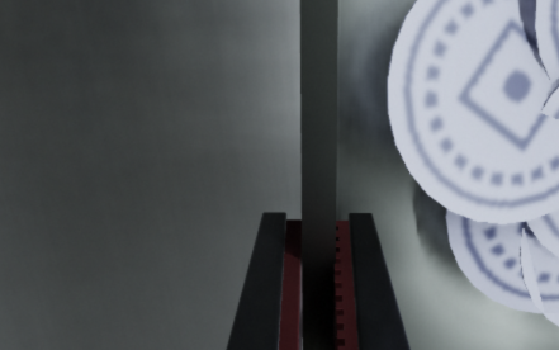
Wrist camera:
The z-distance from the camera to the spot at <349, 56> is 0.17 m.
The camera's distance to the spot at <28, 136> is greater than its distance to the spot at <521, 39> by 0.11 m.
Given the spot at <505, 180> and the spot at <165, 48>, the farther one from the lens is the spot at <165, 48>.
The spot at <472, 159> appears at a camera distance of 0.16 m.
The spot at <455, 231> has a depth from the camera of 0.18 m.
